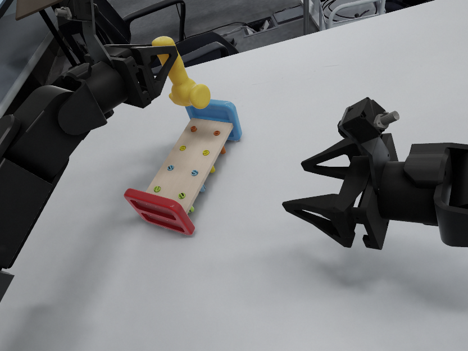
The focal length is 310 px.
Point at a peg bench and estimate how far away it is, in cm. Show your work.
Location: (189, 160)
Endpoints: (153, 224), (215, 99)
Size in the image = √((215 - 153)² + (224 - 99)²) = 140 px
Real size ≈ 25.1 cm
Depth = focal length · real size / size in the image = 310 · 25.1 / 140 = 55.6 cm
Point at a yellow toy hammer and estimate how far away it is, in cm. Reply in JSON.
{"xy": [190, 89], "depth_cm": 49.1}
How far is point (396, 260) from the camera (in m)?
0.43
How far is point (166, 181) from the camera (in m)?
0.55
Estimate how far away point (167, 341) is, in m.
0.44
